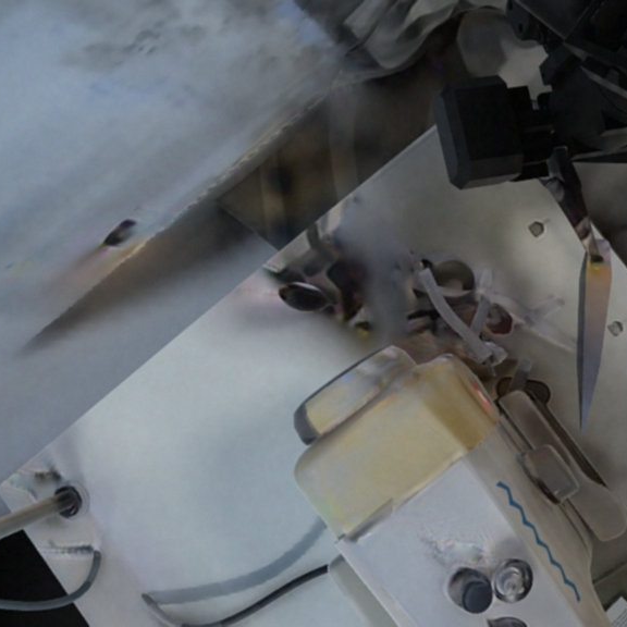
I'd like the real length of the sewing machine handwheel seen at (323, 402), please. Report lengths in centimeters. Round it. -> roughly 9 centimetres
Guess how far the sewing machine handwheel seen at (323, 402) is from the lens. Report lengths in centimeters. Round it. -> roughly 62 centimetres
